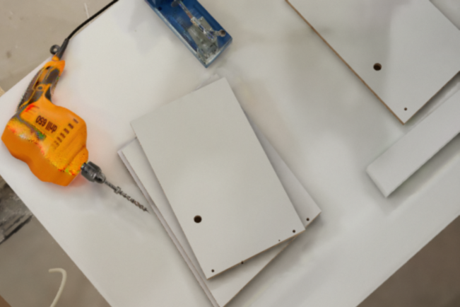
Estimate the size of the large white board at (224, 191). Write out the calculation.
Physical size ~ 38.7 cm
Endpoints: (178, 99), (256, 255)
Apparent size = sqrt((256 - 178)**2 + (255 - 99)**2) = 174 px
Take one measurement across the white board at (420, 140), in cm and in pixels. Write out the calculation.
Physical size ~ 7.2 cm
Endpoints: (411, 130), (433, 156)
Apparent size = sqrt((433 - 411)**2 + (156 - 130)**2) = 34 px
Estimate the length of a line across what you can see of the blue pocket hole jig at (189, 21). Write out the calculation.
Physical size ~ 8.8 cm
Endpoints: (175, 34), (204, 8)
Apparent size = sqrt((204 - 175)**2 + (34 - 8)**2) = 39 px
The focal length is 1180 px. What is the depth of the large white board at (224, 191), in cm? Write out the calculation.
Distance = focal length * physical size / apparent size = 1180 * 38.7 / 174 = 262.4 cm
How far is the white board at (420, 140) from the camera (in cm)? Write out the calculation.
Distance = focal length * physical size / apparent size = 1180 * 7.2 / 34 = 249.9 cm
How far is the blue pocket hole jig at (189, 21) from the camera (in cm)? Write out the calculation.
Distance = focal length * physical size / apparent size = 1180 * 8.8 / 39 = 266.3 cm
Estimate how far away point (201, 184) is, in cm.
254.1
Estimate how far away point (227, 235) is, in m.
2.506
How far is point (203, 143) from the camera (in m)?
2.564
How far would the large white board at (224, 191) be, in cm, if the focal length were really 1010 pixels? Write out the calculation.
Distance = focal length * physical size / apparent size = 1010 * 38.7 / 174 = 224.6 cm
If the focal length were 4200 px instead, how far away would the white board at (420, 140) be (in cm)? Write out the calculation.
Distance = focal length * physical size / apparent size = 4200 * 7.2 / 34 = 889.4 cm
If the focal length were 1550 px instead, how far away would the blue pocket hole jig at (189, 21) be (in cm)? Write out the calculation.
Distance = focal length * physical size / apparent size = 1550 * 8.8 / 39 = 349.7 cm
